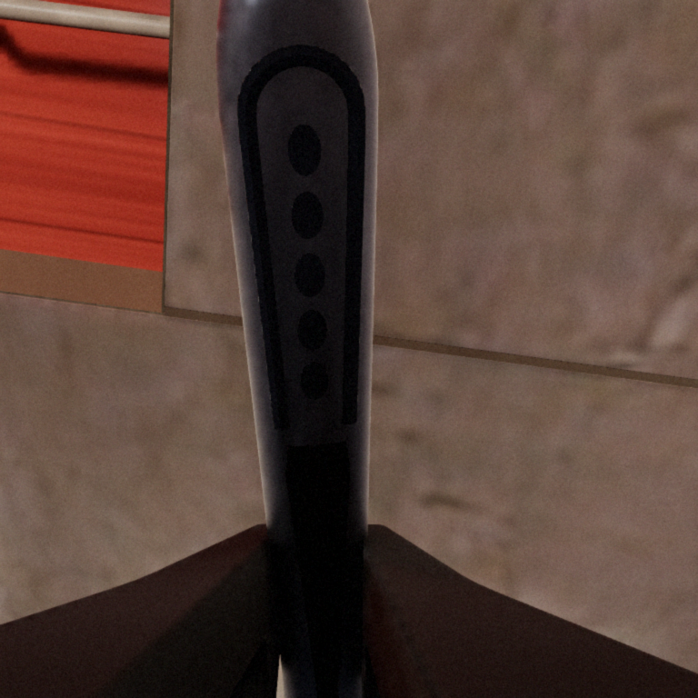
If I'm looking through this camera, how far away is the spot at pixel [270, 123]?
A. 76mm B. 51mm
B
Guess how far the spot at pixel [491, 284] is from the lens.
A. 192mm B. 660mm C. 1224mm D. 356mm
A
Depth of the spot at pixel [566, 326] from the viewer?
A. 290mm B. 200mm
B
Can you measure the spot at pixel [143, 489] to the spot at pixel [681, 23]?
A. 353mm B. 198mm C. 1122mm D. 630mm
B
